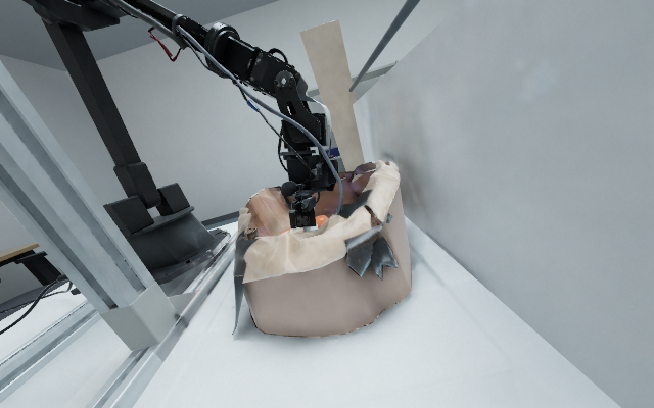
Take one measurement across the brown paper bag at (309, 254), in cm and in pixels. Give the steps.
Physical size ≈ 16.5 cm
Opposite edges: (234, 266), (407, 240)
Size in the image = sqrt((407 - 234)^2 + (266 - 240)^2) = 175 px
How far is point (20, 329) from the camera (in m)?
0.346
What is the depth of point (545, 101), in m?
0.086
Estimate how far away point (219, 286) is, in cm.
27.4
